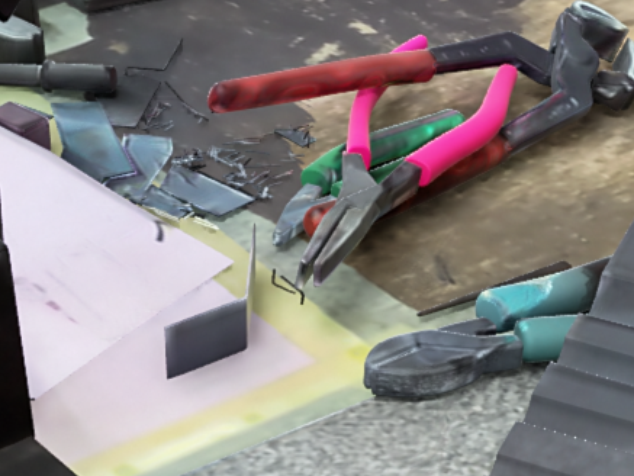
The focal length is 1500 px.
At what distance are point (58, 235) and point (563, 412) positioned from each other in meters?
0.34

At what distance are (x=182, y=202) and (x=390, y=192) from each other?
0.297 ft

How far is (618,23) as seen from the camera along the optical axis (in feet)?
2.20

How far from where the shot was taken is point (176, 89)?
26.78 inches

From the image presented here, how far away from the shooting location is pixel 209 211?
0.58 metres

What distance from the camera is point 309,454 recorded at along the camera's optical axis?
1.368ft

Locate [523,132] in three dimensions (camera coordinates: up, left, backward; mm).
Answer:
(43, -84, -621)

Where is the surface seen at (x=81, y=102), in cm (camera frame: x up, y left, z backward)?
(6.0, 10.4, -66.1)

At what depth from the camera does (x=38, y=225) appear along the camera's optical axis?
0.57 meters

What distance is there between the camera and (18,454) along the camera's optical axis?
443 millimetres

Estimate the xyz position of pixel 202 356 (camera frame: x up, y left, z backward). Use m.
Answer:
(-0.040, 0.038, -0.499)

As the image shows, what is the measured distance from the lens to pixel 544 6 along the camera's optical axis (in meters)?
0.76

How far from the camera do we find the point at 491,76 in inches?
27.44

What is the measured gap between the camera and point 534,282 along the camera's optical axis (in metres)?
0.47
